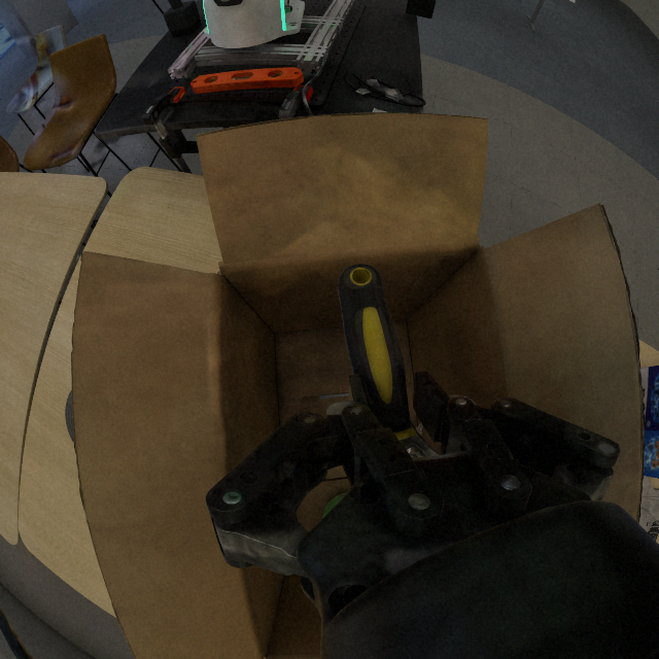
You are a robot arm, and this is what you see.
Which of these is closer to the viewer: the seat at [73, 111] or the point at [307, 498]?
point at [307, 498]
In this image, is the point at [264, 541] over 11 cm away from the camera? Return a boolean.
false
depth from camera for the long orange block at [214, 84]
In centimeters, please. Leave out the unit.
40.8
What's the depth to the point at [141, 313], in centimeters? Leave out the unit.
18.4
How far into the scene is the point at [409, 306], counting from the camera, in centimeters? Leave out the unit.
40.4
